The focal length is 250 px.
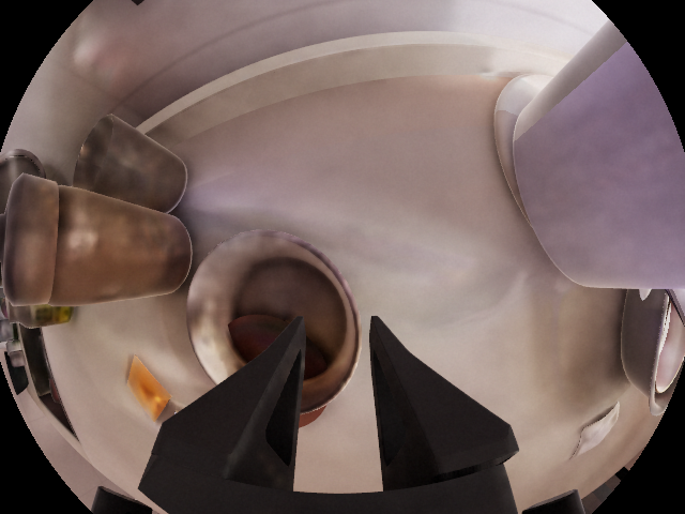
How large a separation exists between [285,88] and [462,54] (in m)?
0.147

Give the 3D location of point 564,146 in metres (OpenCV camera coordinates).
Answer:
(0.110, -0.055, 0.078)

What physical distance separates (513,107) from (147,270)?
0.294 meters

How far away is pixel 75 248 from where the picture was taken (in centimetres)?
7.2

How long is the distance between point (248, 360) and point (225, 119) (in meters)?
0.203

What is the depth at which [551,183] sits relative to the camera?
9.6 centimetres

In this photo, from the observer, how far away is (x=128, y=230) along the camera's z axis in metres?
0.111

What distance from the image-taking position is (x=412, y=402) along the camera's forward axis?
4.8cm

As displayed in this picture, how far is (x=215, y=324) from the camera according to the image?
151 mm

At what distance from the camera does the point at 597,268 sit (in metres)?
0.086

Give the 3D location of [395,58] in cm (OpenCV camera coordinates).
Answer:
(4.0, -15.1, 14.2)

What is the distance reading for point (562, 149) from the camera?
80 millimetres

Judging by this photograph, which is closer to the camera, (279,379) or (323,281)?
(279,379)

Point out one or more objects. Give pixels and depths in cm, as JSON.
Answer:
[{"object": "brown cylindrical container", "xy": [134, 242], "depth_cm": 11.5}, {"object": "orange sachet", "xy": [139, 376], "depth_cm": 18.3}]

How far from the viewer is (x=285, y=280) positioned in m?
0.166

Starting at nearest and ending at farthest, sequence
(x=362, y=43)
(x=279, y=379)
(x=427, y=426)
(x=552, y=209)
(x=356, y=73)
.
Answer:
(x=427, y=426), (x=279, y=379), (x=552, y=209), (x=362, y=43), (x=356, y=73)

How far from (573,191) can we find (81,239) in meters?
0.250

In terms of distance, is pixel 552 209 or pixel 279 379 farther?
pixel 552 209
